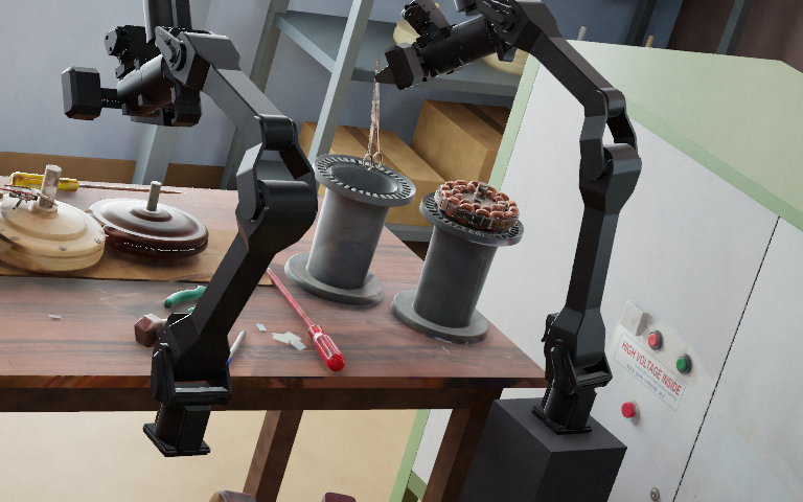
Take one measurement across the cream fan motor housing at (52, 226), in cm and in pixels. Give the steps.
Real span ≈ 15.1 cm
Endpoints: (52, 165), (52, 272)
Span in the image = 272 - 165 = 107 px
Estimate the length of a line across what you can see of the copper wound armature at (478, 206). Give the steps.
Real span ≈ 12.4 cm
Endpoints: (440, 186), (514, 225)
Span in the image = √((514 - 440)² + (225 - 186)²) = 84 px
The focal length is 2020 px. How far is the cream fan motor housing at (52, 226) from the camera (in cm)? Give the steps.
Distance from the camera = focal length · real span / span in the image = 2020 · 15.1 / 107 = 285.1 cm
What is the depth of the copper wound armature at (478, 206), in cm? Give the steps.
Distance from the camera = focal length · real span / span in the image = 2020 · 12.4 / 84 = 298.2 cm
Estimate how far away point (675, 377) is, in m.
3.27
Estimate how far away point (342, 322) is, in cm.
291.5
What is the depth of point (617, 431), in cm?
337.8
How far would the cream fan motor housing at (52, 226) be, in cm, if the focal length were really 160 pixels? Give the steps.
Distance from the camera = focal length · real span / span in the image = 160 · 15.1 / 107 = 22.6 cm
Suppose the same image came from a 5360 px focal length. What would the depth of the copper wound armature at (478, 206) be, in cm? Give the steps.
Distance from the camera = focal length · real span / span in the image = 5360 · 12.4 / 84 = 791.2 cm
